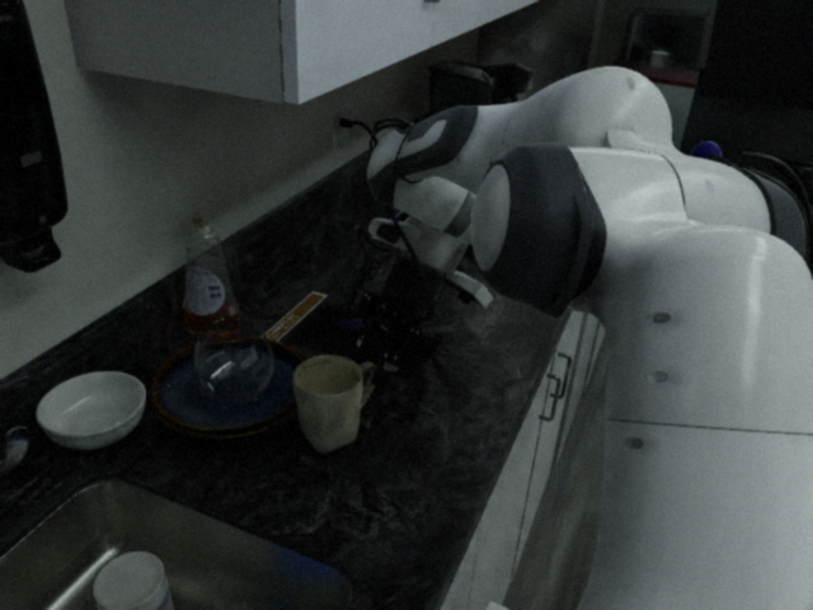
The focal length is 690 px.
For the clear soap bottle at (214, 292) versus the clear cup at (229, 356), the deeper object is the clear soap bottle.
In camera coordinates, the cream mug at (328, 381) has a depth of 98.2 cm.
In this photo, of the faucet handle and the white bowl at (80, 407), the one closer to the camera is the faucet handle.
